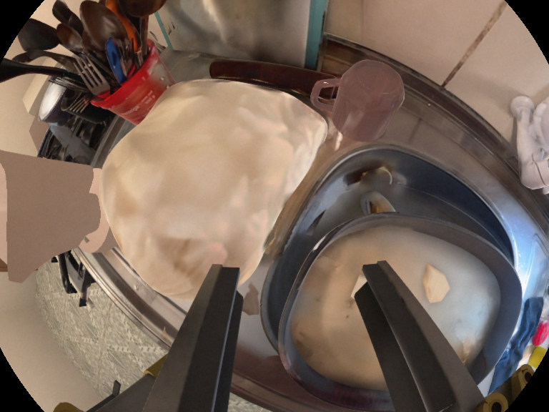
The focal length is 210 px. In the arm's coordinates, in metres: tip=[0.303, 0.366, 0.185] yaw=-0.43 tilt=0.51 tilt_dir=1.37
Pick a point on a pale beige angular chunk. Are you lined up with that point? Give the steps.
Pale beige angular chunk: at (436, 291)
Going straight down, the gripper lands at: (301, 246)
Offset right in the image ≈ 0.177 m
Offset up in the image ≈ -0.060 m
Image right, in the arm's axes = (cos(yaw), sin(yaw)) = (cos(-0.43), sin(-0.43)) = (0.909, -0.417)
Image up, in the arm's axes = (-sin(yaw), cos(yaw)) = (0.417, 0.909)
Move = offset right × image right + offset up × image up = 0.177 × (0.909, -0.417) + (-0.060) × (0.417, 0.909) = (0.136, -0.128) m
Goal = tip + move = (0.303, 0.366) + (0.136, -0.128) = (0.439, 0.238) m
Length of the move = √(0.136² + (-0.128)²) = 0.187 m
Lined up (within 0.02 m)? 0.187 ≥ 0.02, so no
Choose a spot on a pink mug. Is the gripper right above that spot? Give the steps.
Pink mug: at (357, 101)
Going straight down, the gripper lands at: (301, 246)
Offset right in the image ≈ 0.064 m
Offset up in the image ≈ 0.153 m
Image right, in the arm's axes = (cos(yaw), sin(yaw)) = (cos(-0.43), sin(-0.43)) = (0.909, -0.417)
Image up, in the arm's axes = (-sin(yaw), cos(yaw)) = (0.417, 0.909)
Move = offset right × image right + offset up × image up = 0.064 × (0.909, -0.417) + 0.153 × (0.417, 0.909) = (0.122, 0.112) m
Goal = tip + move = (0.303, 0.366) + (0.122, 0.112) = (0.425, 0.478) m
Length of the move = √(0.122² + 0.112²) = 0.166 m
Lined up (within 0.02 m)? 0.166 ≥ 0.02, so no
